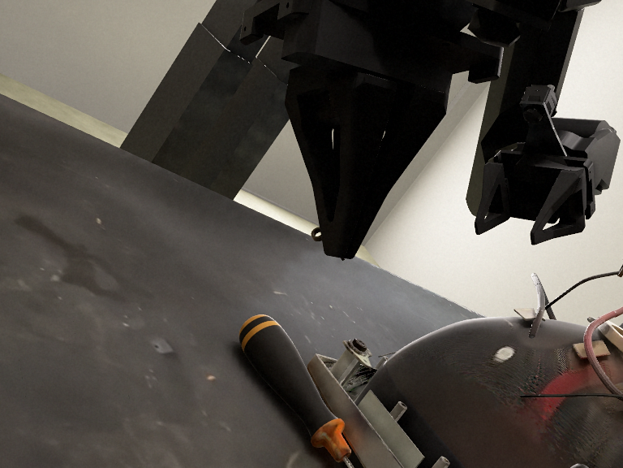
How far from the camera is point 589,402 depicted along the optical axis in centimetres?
40.7

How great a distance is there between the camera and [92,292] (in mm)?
455

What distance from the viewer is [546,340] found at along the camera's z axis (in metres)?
0.451

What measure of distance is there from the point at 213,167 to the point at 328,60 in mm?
663

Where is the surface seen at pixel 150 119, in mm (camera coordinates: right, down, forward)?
(-197, -139, 868)

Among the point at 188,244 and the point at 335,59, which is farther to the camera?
the point at 188,244

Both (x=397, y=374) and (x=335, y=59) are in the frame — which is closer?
(x=335, y=59)

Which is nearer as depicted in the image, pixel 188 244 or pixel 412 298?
pixel 188 244

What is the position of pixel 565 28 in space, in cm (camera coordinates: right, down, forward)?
(32.4, -26.1, 88.6)

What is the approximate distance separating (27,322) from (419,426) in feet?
0.803

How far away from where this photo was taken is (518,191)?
75.7 cm

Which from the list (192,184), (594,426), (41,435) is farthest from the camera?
(192,184)

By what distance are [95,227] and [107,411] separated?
0.197 m

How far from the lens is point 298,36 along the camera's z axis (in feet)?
0.868

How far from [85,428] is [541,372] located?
0.265 meters

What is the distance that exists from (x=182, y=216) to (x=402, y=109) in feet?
1.324

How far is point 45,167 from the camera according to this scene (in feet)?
1.855

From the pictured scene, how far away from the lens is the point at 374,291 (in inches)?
32.89

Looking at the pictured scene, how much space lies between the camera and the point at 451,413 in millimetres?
441

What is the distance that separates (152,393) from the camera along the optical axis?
15.91 inches

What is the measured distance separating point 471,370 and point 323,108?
0.723ft

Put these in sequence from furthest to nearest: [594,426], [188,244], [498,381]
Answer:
[188,244], [498,381], [594,426]

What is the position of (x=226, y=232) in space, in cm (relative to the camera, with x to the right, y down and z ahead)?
(-8.3, -0.1, 69.4)
